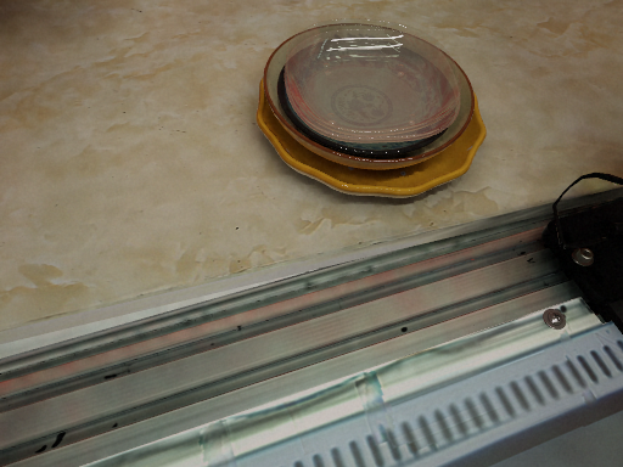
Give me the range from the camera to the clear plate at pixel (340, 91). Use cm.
roughly 42 cm
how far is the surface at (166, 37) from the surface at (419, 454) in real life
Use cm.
roughly 44 cm
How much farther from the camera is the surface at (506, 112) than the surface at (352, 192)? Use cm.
roughly 10 cm
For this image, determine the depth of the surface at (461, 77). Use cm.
roughly 43 cm
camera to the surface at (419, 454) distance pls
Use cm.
roughly 29 cm
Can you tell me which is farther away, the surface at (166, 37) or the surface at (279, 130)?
the surface at (166, 37)
